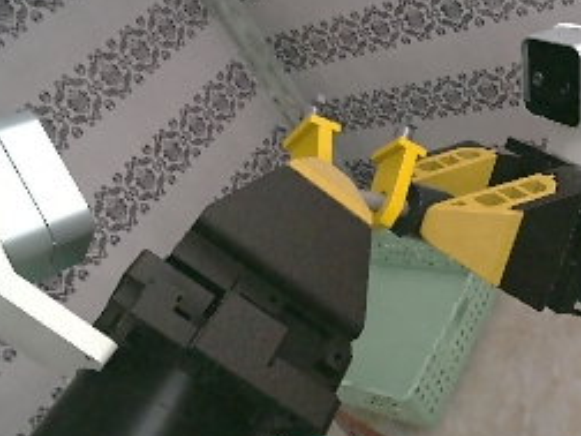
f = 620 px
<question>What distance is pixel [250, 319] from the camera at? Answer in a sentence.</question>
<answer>The range from the camera to pixel [250, 319] is 16.8 centimeters.</answer>
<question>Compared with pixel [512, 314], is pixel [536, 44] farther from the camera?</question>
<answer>nope</answer>
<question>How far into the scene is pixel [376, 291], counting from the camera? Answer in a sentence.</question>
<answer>In camera coordinates, pixel [376, 291] has a depth of 98.3 centimeters.</answer>
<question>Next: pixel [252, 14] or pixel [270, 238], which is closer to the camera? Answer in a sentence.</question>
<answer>From the camera's viewpoint, the closer of pixel [252, 14] and pixel [270, 238] is pixel [270, 238].</answer>
